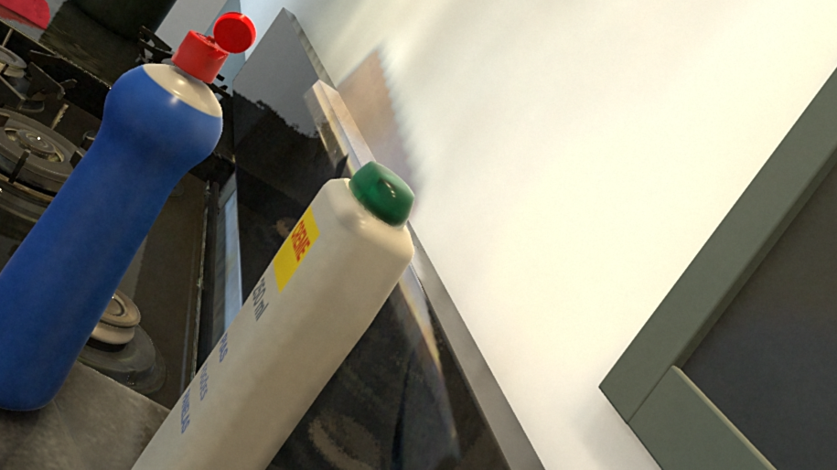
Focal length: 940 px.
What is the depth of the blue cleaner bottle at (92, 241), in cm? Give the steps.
Real span: about 5.6 cm
Edges: (44, 211), (129, 265)
Span in pixels = sqrt((129 - 44)^2 + (265 - 211)^2) = 101 px
Depth = focal length * real span / span in pixels = 940 * 5.6 / 101 = 52.1 cm
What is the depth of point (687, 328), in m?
0.368
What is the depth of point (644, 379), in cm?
37.3
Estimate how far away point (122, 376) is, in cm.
73.0
